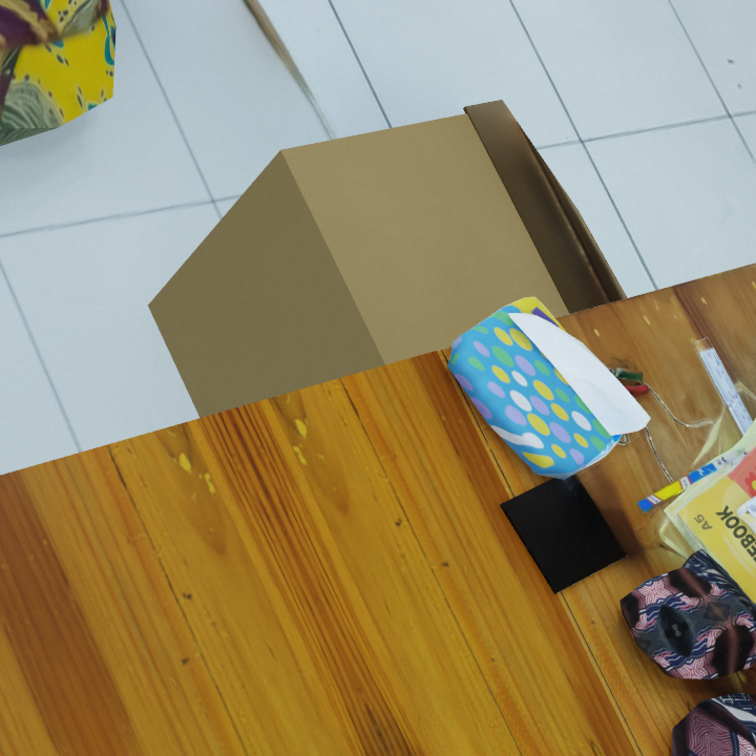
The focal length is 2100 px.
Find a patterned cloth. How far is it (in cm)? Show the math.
Position in the image: (718, 637)
Edges: (654, 577), (745, 668)
Span in the image = √((745 − 654)² + (668 − 577)²) = 129 px
Physical span ≈ 13.6 cm
Depth = focal length × physical span ÷ span in the image = 2100 × 13.6 ÷ 129 = 221.4 cm
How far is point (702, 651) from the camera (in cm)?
218.5
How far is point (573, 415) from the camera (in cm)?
225.7
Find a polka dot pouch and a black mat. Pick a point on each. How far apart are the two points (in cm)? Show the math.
Polka dot pouch: at (540, 413), depth ≈ 223.5 cm
Black mat: at (565, 539), depth ≈ 221.5 cm
Difference across the image ≈ 13.5 cm
Depth difference = 223.5 − 221.5 = 2.0 cm
Total distance = √(difference across the image² + depth difference²) = √(13.5² + 2.0²) = 13.6 cm
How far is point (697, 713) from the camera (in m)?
2.18
